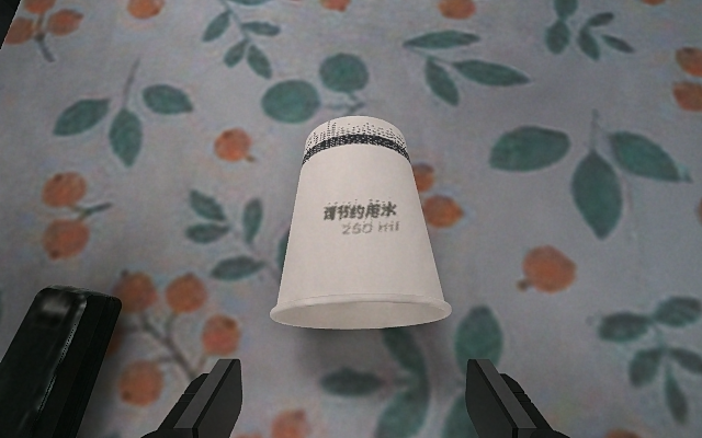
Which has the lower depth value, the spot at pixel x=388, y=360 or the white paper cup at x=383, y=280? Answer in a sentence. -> When the spot at pixel x=388, y=360 and the white paper cup at x=383, y=280 are compared by distance to the camera, the closer is the white paper cup at x=383, y=280.
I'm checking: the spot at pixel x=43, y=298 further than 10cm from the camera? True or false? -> true
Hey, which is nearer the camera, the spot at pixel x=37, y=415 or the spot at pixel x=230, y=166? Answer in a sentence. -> Weighing the spot at pixel x=37, y=415 against the spot at pixel x=230, y=166 for camera distance, the nearer is the spot at pixel x=37, y=415.
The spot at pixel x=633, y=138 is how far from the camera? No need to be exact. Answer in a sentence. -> From where the picture was taken, the spot at pixel x=633, y=138 is about 22cm away.
